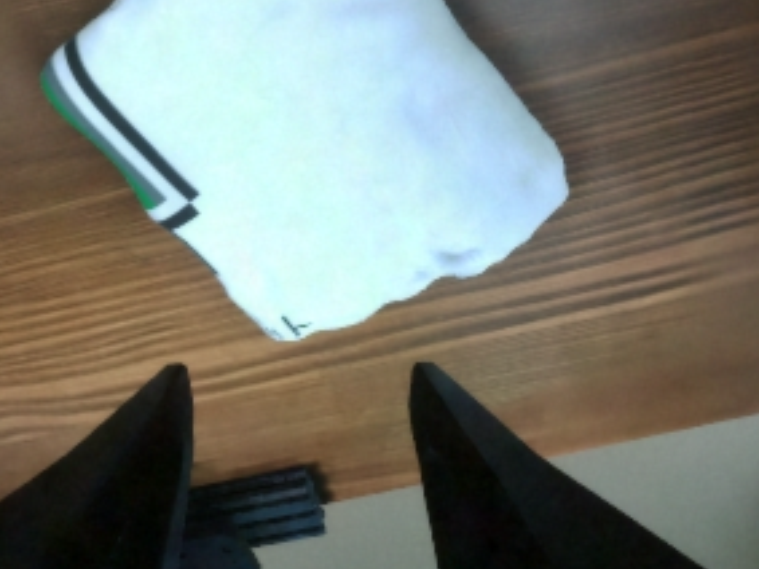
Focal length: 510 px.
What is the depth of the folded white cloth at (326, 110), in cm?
20.4
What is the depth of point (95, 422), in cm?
33.3
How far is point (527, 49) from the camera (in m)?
0.221
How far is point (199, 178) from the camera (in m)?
0.207
